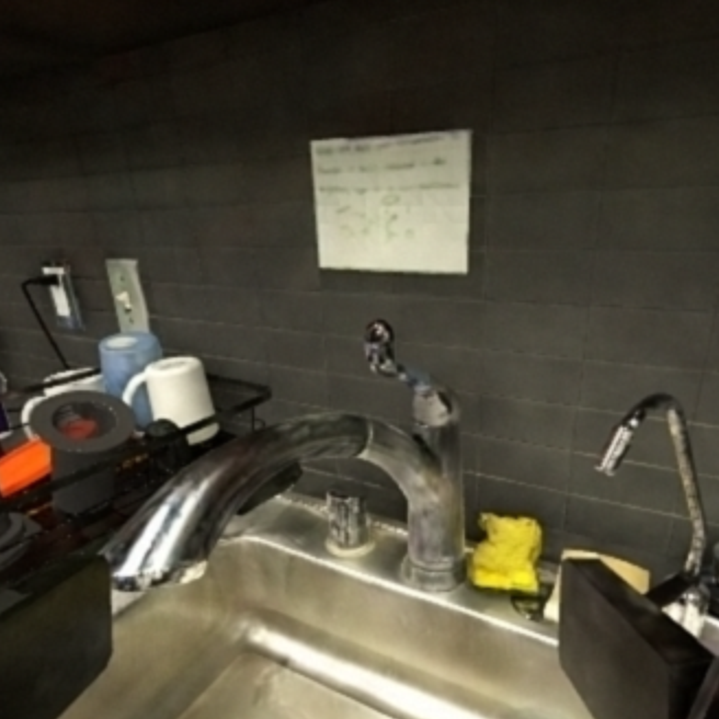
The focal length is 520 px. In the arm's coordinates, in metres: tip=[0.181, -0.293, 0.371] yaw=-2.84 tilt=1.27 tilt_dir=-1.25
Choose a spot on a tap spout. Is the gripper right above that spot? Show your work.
Tap spout: at (421, 468)
Where the gripper would land: below the picture
Gap right in the picture ≈ 0.035 m
Gap up in the picture ≈ 0.284 m
Picture right, in the arm's axes = (cos(yaw), sin(yaw)) = (cos(-2.84), sin(-2.84)) = (-0.955, -0.297)
Picture up, in the arm's axes = (-sin(yaw), cos(yaw)) = (0.297, -0.955)
Move = gap right · picture right + gap up · picture up = 0.035 · (-0.955, -0.297) + 0.284 · (0.297, -0.955) = (0.051, -0.282) m
Target = tip + move = (0.181, -0.293) + (0.051, -0.282) = (0.232, -0.575) m
Length of the move = √(0.051² + (-0.282)²) = 0.287 m
Lined up (within 0.02 m)? 0.287 ≥ 0.02, so no
